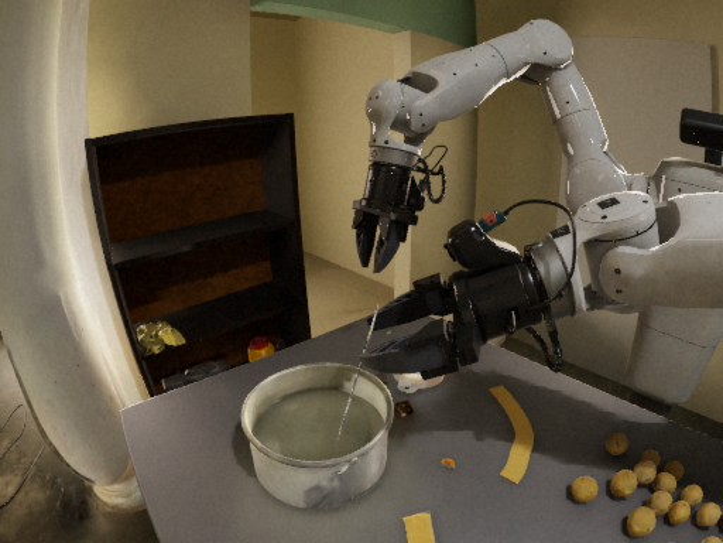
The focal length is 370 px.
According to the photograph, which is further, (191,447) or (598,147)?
(598,147)

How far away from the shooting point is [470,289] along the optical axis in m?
0.308

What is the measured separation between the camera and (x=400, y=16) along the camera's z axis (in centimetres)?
164.5

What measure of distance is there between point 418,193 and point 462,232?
30.7 cm

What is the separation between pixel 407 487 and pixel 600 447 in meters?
0.283

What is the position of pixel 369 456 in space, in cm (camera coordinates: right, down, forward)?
(0.8, 19.8, 36.7)

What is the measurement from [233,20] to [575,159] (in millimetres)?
1314

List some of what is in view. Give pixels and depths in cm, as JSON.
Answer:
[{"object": "yellow ball", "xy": [589, 488], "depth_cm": 32.4}, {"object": "yellow dough strip", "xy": [521, 422], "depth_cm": 48.1}]

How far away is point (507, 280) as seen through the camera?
0.972 ft

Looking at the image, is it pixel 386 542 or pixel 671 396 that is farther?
pixel 671 396

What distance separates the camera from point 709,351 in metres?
0.415

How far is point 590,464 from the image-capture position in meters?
0.386

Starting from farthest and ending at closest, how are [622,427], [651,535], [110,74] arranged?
[110,74], [622,427], [651,535]

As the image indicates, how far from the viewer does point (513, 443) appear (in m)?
0.447

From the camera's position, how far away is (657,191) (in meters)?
0.444

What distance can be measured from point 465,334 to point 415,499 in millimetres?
238

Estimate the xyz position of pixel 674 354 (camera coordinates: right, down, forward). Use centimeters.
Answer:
(52.8, 14.0, 46.2)

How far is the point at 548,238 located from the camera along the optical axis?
30.2 centimetres
